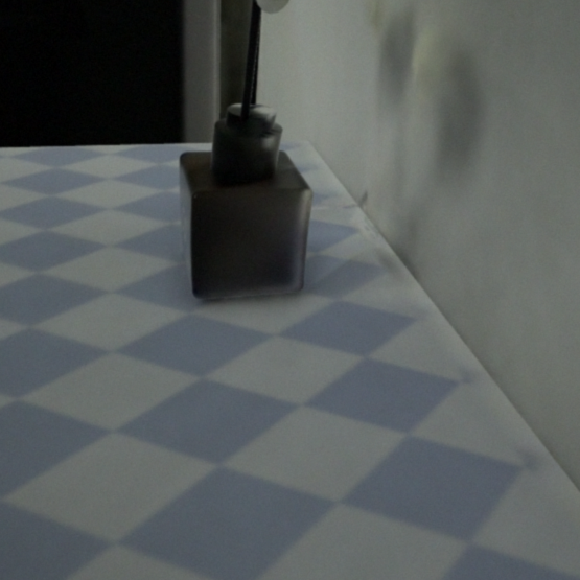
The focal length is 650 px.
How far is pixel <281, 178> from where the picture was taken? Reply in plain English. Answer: Along the camera's viewing axis, pixel <281, 178> is 9.7in out.
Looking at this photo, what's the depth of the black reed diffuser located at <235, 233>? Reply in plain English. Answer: The distance from the camera to the black reed diffuser located at <235, 233> comes out to 9.5in.
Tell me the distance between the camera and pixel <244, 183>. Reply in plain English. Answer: Pixel <244, 183> appears at a camera distance of 9.5in.
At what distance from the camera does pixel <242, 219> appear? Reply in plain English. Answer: The photo places pixel <242, 219> at a depth of 9.4in.
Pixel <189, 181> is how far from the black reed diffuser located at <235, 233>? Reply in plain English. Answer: distance from the black reed diffuser located at <235, 233> to pixel <189, 181> is roughly 1.0in
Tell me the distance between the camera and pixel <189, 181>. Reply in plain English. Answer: Pixel <189, 181> has a depth from the camera of 9.5in.
